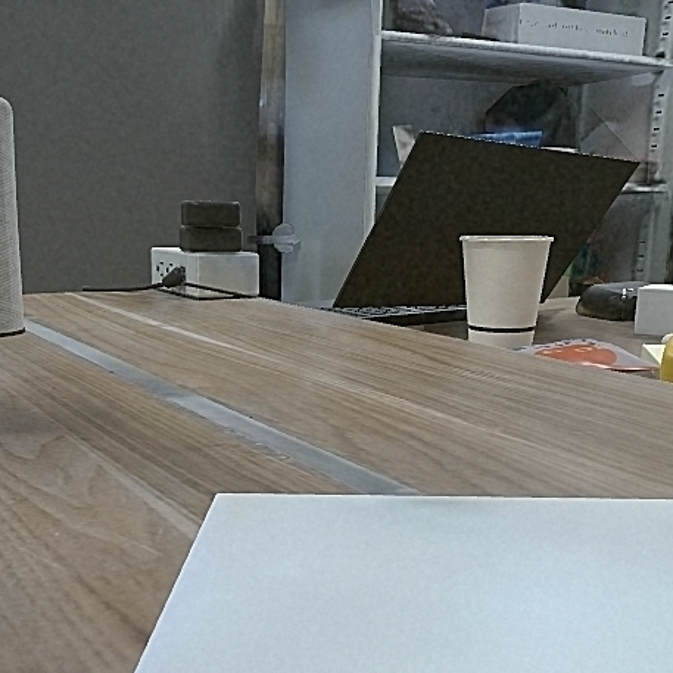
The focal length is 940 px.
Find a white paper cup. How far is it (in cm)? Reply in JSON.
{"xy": [501, 304], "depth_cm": 89.1}
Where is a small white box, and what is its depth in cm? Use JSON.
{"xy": [651, 302], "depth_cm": 100.5}
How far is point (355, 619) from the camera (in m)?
0.089
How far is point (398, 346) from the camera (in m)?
0.684
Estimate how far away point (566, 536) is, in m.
0.111
